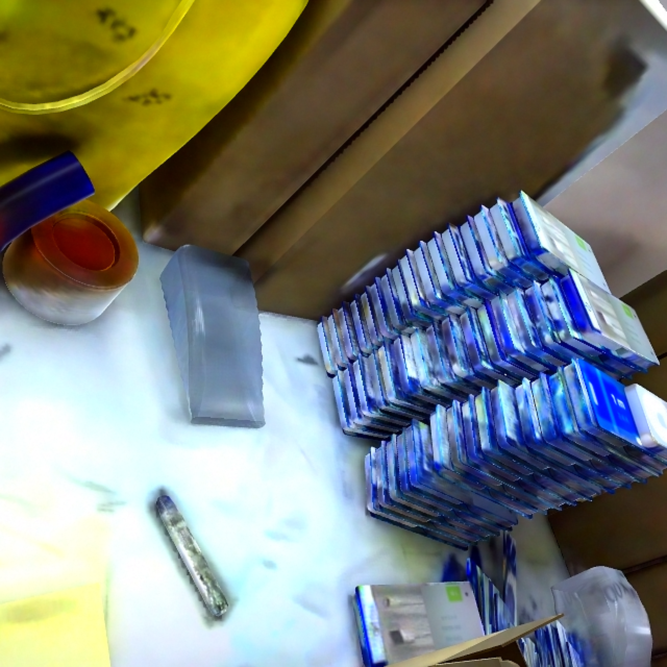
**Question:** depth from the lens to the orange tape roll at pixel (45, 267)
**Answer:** I'd estimate 50.2 centimetres.

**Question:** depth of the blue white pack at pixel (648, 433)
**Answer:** I'd estimate 61.0 centimetres.

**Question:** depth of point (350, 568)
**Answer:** I'd estimate 62.1 centimetres.

